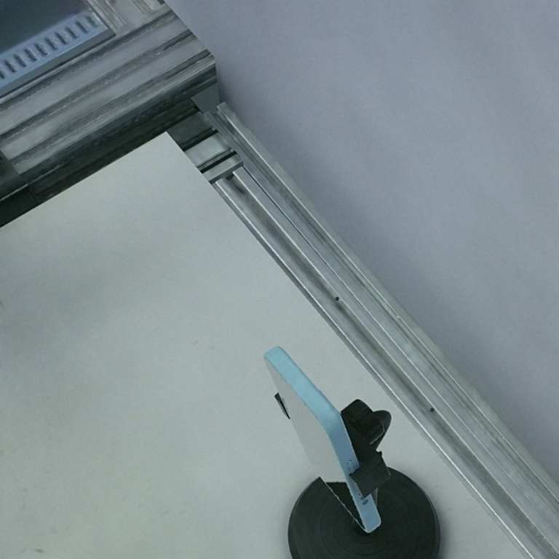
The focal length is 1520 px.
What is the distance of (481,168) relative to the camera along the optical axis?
1043 mm

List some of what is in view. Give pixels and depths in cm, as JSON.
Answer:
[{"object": "light blue phone", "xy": [323, 442], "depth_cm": 94.3}]

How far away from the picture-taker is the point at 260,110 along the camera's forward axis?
136.5cm

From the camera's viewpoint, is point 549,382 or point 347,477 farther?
point 549,382

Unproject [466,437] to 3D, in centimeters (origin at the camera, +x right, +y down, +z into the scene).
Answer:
(15.0, 12.6, 121.8)

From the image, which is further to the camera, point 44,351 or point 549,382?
point 44,351

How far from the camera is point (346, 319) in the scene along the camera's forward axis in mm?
1288

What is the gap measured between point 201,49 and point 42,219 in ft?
0.756

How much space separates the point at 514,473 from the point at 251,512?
22.1 centimetres

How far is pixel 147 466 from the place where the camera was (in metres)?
1.191

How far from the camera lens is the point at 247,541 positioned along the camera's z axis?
1156 millimetres

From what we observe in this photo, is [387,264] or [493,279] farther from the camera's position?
[387,264]

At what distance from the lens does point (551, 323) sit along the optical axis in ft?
3.535

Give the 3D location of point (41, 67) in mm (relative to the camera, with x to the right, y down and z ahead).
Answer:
(-219, -195, 1403)

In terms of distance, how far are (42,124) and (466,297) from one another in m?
0.435

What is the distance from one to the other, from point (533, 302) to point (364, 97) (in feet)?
0.669

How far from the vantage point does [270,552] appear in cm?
115.0

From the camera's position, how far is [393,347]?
126.2 centimetres
